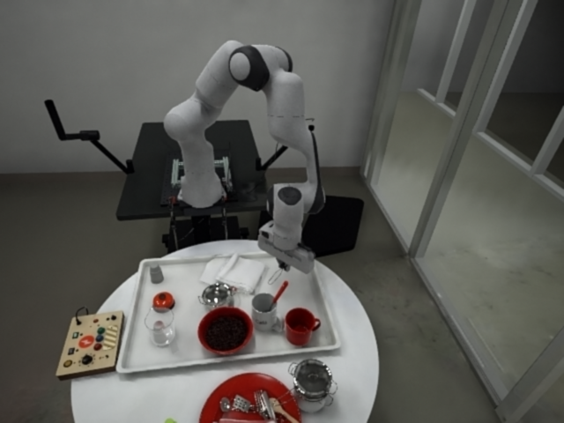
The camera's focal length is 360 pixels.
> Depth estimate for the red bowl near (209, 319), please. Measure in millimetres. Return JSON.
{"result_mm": 1115}
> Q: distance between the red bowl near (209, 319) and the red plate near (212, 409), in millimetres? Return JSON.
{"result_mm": 261}
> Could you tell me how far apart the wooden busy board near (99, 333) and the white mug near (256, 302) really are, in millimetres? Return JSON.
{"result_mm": 478}
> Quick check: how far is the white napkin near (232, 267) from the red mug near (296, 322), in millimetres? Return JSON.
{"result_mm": 322}
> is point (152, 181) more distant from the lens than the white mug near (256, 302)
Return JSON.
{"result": true}
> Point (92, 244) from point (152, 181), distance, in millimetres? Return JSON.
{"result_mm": 1249}
